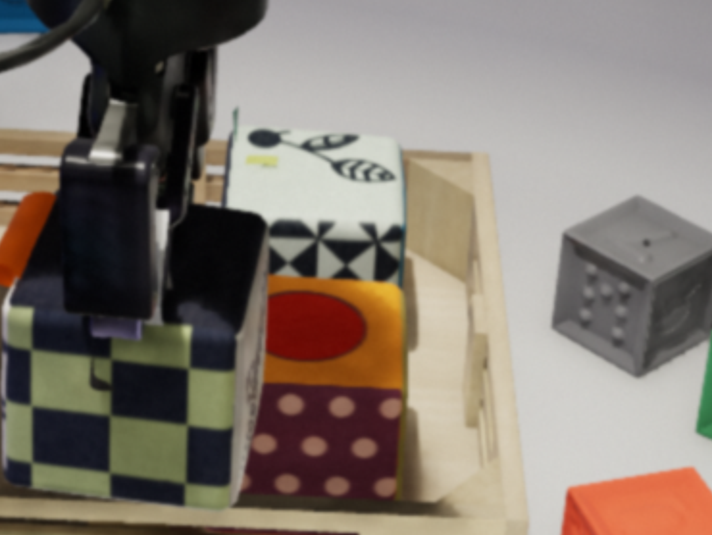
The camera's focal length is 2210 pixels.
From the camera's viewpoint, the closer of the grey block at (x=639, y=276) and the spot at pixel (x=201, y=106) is the spot at pixel (x=201, y=106).
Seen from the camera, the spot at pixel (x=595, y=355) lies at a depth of 1011 millimetres.
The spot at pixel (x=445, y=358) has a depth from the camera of 992 millimetres.
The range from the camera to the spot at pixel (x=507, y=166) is 1157 millimetres.
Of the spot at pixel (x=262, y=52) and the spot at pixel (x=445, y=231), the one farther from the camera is the spot at pixel (x=262, y=52).
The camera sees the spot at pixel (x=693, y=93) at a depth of 1242 millimetres.
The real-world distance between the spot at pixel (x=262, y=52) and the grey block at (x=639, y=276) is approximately 355 millimetres.
